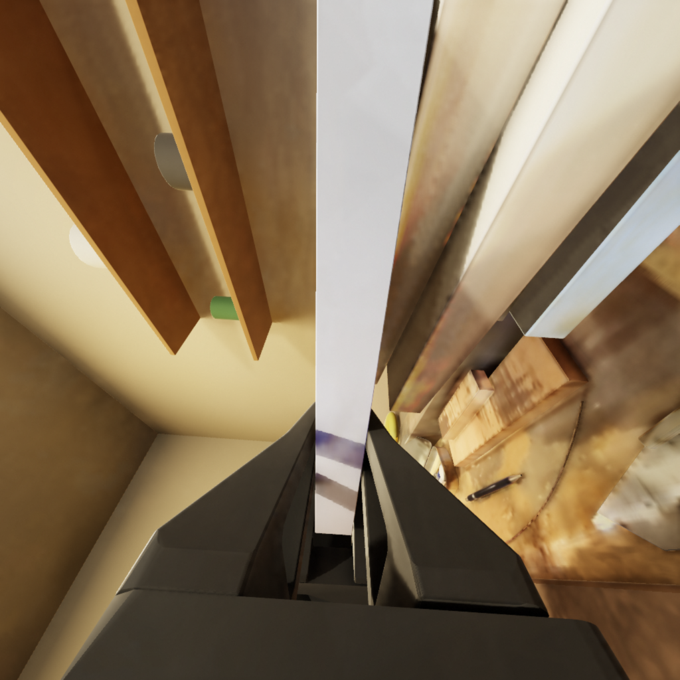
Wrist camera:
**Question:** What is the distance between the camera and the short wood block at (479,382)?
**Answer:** 304 mm

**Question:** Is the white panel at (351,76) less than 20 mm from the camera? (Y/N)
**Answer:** N

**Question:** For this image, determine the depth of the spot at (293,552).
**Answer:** 79 mm

